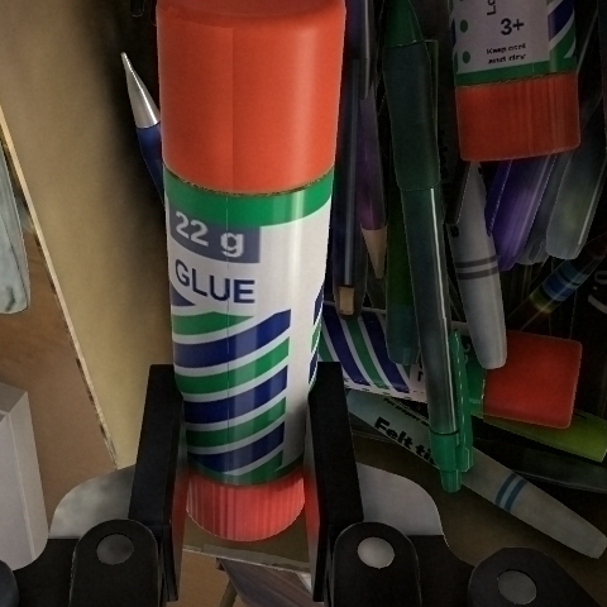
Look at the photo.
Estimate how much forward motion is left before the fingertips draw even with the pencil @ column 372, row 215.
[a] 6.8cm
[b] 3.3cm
[a] 6.8cm
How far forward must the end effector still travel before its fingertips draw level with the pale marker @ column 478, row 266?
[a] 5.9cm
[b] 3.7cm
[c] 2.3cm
[a] 5.9cm
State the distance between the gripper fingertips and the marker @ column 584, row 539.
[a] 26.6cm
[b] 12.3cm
[b] 12.3cm
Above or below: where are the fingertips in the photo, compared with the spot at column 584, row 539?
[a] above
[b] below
[a] above
